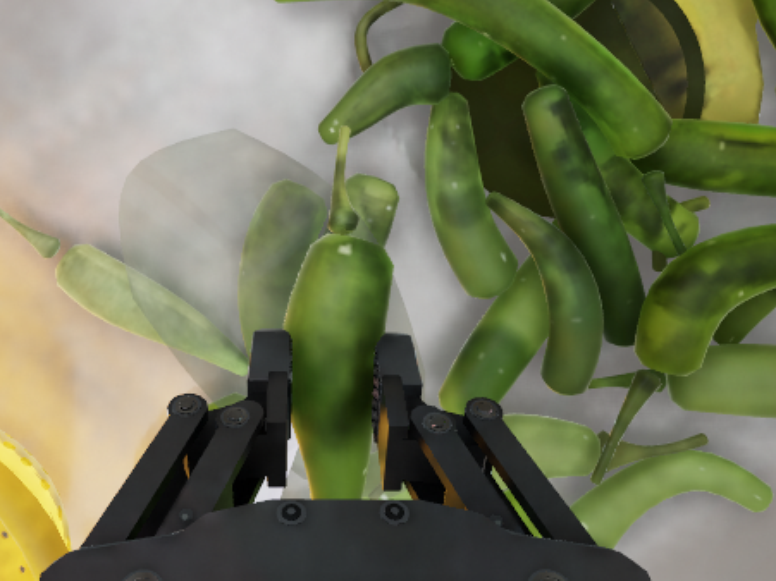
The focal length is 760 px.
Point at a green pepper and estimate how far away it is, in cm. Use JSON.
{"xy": [332, 387], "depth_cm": 16.1}
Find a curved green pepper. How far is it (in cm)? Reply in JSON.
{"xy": [668, 471], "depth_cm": 24.3}
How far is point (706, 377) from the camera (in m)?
0.235
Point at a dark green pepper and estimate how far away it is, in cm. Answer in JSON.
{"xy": [587, 214], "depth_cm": 22.3}
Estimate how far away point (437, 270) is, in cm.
25.5
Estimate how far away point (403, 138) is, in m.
0.257
